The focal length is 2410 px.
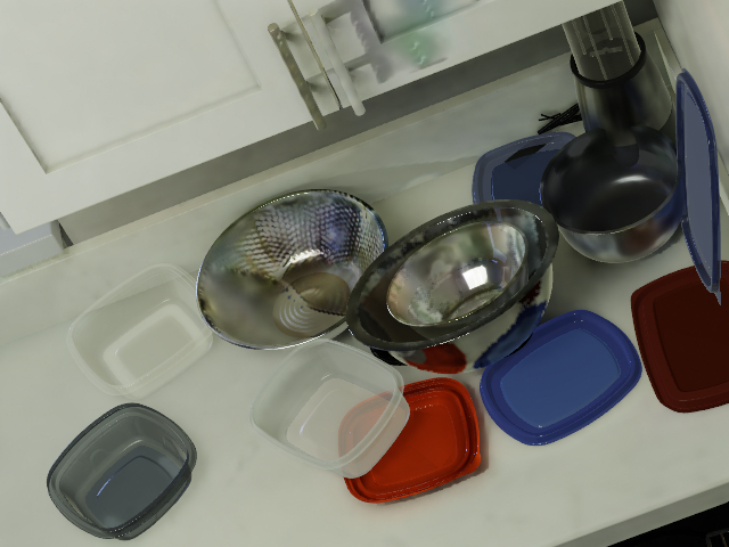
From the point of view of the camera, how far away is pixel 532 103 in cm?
316.6

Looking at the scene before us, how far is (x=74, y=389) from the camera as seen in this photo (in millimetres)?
3199

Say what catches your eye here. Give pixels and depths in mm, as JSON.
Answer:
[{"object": "blue lid", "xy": [546, 392], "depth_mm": 2937}, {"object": "shiny metal bowl", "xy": [297, 239], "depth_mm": 3195}, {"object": "small metal bowl", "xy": [612, 212], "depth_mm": 3089}, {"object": "clear plastic container", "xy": [139, 341], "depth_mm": 3212}, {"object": "shiny steel mixing bowl", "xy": [541, 227], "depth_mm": 2952}]

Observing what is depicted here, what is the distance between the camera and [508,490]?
2.87m

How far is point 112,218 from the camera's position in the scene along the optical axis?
3.19 metres

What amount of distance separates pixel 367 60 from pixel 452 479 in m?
0.55

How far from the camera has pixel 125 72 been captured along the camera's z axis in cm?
259.6

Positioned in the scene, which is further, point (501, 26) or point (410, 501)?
point (410, 501)

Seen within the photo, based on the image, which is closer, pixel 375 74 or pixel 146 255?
pixel 375 74

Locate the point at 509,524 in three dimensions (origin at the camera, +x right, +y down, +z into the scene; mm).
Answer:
(171, 295, 2836)

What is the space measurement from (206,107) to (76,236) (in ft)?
1.98

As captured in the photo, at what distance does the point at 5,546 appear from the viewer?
3.06 m

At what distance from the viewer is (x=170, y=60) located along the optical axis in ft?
8.52

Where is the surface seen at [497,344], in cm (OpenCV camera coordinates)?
(15.8, 8.5, 287.0)

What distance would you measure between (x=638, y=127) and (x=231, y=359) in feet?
1.99

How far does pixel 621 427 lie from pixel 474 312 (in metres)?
0.22

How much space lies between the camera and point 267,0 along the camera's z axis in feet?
8.38

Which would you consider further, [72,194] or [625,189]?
[625,189]
